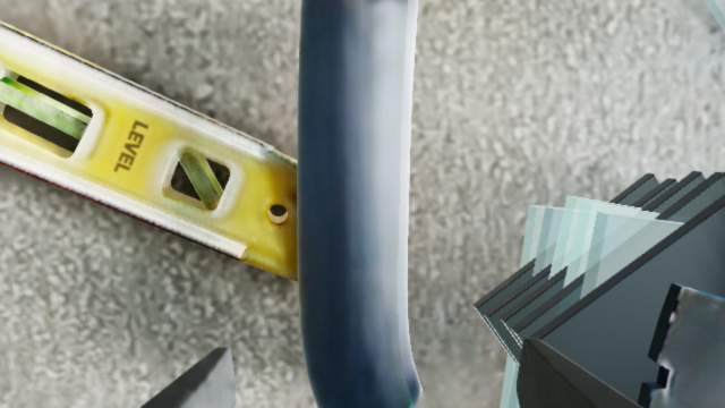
The approach depth from the fingertips to the clear square at pixel (x=634, y=235) is about 7 cm.
The distance from the camera to the yellow spirit level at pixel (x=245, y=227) is 21 cm.
Measured at the fingertips, my distance to point (x=0, y=105) is 17 cm.
In the gripper's forward direction, the gap from the tips to point (x=317, y=86) measures 8 cm.
